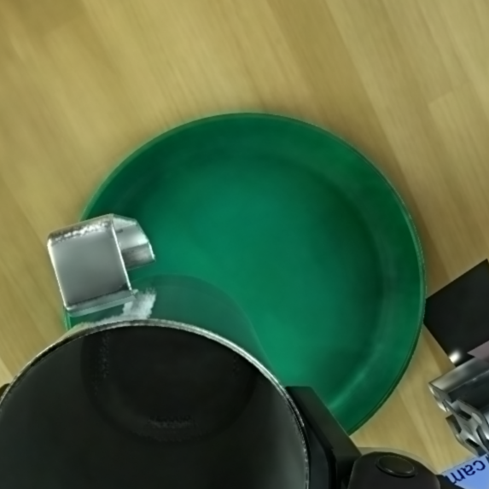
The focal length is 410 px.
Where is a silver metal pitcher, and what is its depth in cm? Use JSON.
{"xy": [107, 424], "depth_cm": 15.9}
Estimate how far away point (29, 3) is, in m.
0.207
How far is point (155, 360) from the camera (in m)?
0.165
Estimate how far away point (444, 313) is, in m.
0.235
